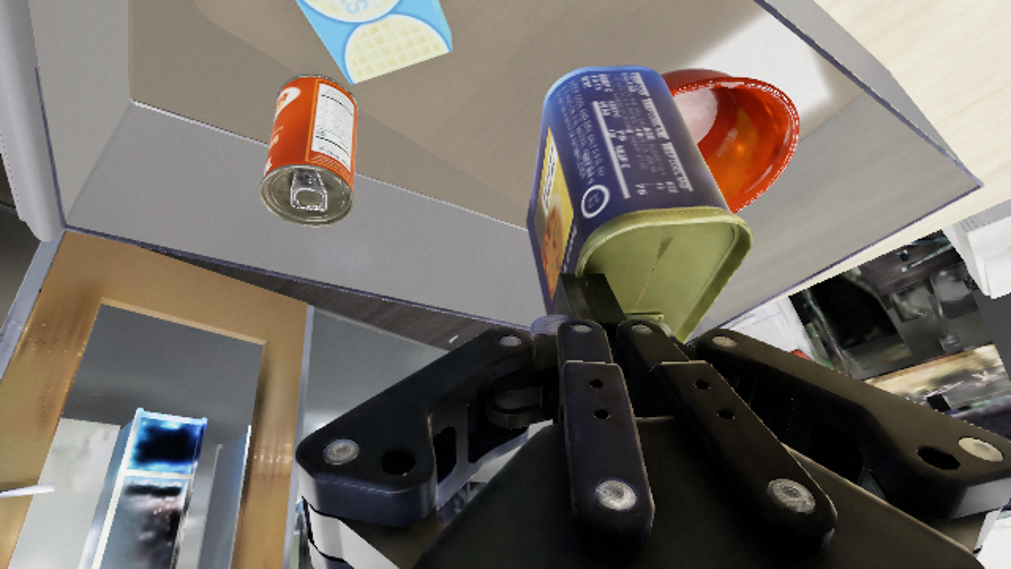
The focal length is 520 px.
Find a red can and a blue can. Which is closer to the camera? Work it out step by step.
Red can: at (291, 171), depth: about 29.9 cm
Blue can: at (646, 241), depth: about 15.8 cm
Depths: 15.8 < 29.9
Answer: blue can
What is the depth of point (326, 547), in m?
0.09
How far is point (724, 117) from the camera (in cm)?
40.5
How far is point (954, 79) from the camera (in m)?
0.41
